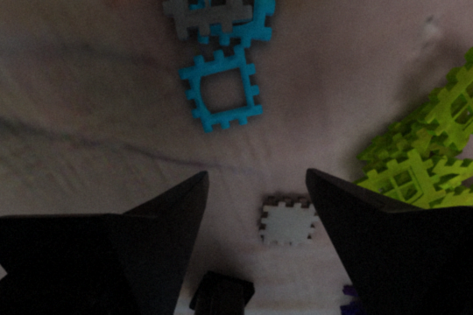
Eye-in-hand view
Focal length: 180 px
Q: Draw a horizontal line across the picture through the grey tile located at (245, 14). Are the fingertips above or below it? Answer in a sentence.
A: The fingertips appear below the grey tile located at (245, 14) in the picture.
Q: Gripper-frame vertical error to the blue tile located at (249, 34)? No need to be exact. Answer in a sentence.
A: The TCP, moving up or down in the end effector's frame to center on the blue tile located at (249, 34), needs to go 8 centimetres up.
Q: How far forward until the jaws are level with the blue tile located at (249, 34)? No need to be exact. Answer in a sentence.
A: Only counting the approach direction, the blue tile located at (249, 34) is forward of the fingertip plane by 4 centimetres.
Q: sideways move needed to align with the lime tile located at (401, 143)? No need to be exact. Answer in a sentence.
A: The lateral offset of the lime tile located at (401, 143) from the gripper fingertips is 11 centimetres to the right.
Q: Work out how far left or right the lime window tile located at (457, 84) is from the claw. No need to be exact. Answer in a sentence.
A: The TCP must translate sideways to align with the lime window tile located at (457, 84), by 12 centimetres to the right.
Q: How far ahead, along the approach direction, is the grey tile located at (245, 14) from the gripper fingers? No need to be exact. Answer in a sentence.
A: The forward offset of the grey tile located at (245, 14) from the gripper's fingertips along the approach axis is 4 centimetres.
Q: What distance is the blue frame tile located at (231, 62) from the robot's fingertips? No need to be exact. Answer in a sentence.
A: The Euclidean distance from the gripper fingertips to the blue frame tile located at (231, 62) is 8 centimetres.
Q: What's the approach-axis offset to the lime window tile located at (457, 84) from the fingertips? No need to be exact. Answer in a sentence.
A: Looking down the gripper's axis, the fingertips are behind the lime window tile located at (457, 84) by 2 centimetres.
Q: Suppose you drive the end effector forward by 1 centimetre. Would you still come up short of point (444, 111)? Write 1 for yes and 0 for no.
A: 1
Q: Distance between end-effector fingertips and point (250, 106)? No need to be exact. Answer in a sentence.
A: The Euclidean distance from the gripper fingertips to point (250, 106) is 6 centimetres.
